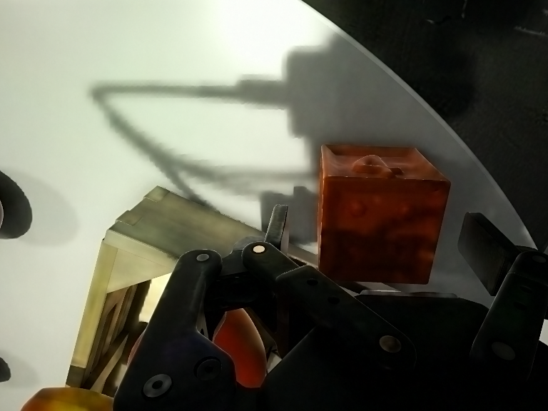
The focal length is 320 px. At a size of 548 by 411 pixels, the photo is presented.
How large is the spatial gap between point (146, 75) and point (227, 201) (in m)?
0.080

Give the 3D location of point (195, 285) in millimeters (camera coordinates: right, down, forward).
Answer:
(-23, 24, 99)

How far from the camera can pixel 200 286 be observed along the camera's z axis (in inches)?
3.91

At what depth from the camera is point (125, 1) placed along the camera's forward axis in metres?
0.164

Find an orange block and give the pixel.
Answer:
[368,213]

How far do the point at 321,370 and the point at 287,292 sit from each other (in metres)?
0.025

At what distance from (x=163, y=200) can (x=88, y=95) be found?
0.068 m

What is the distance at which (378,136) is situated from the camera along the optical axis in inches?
6.86

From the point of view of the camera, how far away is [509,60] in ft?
2.492

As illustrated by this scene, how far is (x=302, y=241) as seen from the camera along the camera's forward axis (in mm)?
210

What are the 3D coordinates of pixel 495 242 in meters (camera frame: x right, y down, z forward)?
(0.089, 0.015, 0.119)

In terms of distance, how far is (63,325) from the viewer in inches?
10.55

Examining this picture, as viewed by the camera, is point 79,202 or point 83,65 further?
point 79,202

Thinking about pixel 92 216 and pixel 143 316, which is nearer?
pixel 92 216

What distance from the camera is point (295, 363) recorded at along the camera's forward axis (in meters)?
0.075

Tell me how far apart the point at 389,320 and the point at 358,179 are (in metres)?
0.062

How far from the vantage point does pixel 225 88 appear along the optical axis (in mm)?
175

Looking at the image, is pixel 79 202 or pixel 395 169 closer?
pixel 395 169
